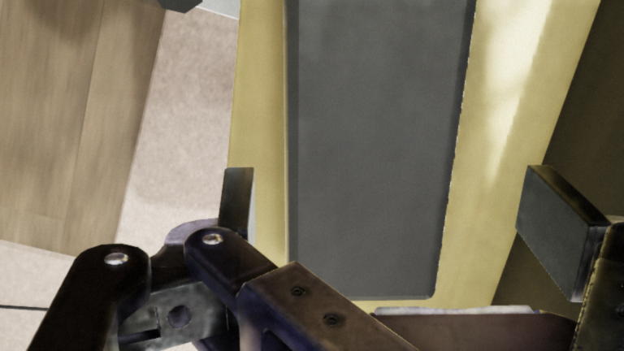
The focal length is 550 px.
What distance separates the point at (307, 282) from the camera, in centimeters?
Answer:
9.5
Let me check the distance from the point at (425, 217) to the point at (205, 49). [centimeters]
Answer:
79.5
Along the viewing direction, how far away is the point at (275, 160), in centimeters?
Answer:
24.1
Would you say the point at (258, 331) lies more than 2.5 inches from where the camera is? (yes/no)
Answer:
yes
